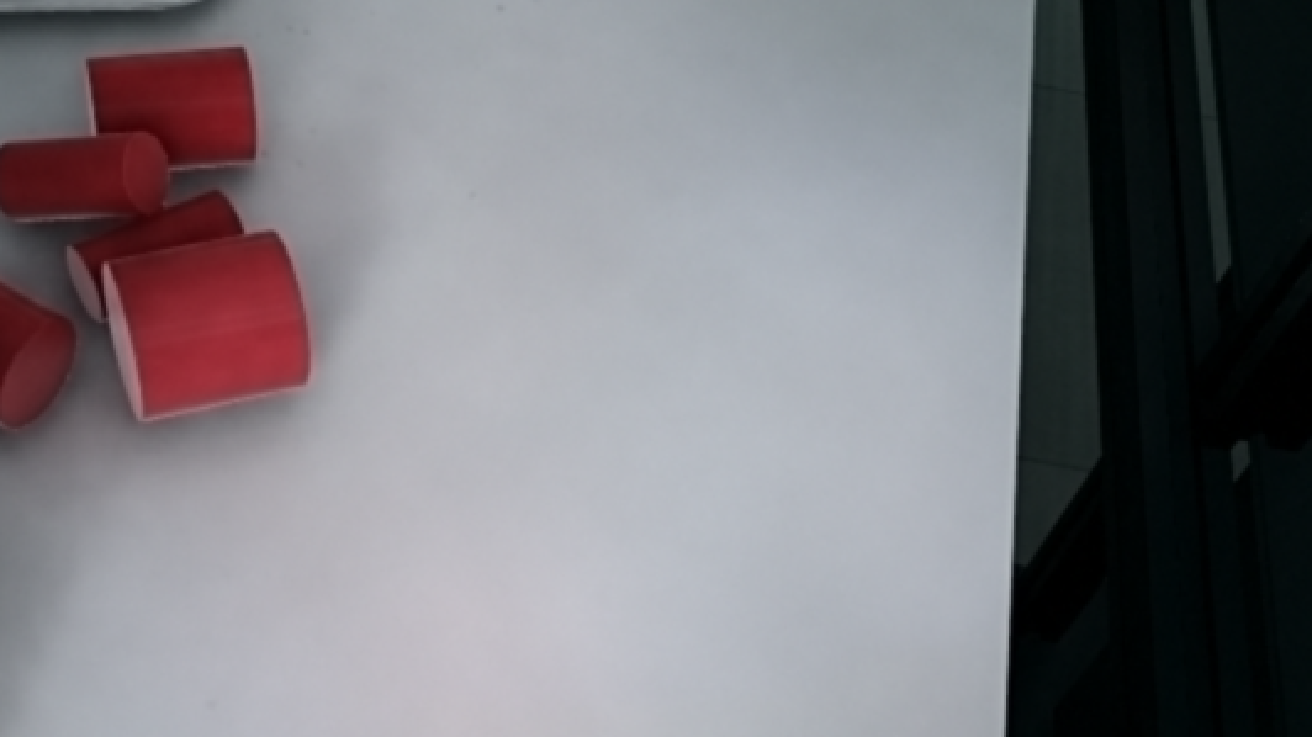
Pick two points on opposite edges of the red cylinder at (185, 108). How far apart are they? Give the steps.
Actual span ≈ 4.9 cm
Endpoints: (91, 116), (253, 104)
Apparent span = √((253 - 91)² + (116 - 104)²) = 162 px
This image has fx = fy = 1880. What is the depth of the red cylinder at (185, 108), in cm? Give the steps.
Depth = focal length · actual span / apparent span = 1880 · 4.9 / 162 = 56.9 cm
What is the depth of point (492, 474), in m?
0.550
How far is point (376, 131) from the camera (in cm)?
61.5
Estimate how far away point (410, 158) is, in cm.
61.0
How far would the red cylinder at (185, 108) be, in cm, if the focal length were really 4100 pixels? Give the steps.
Depth = focal length · actual span / apparent span = 4100 · 4.9 / 162 = 124.0 cm
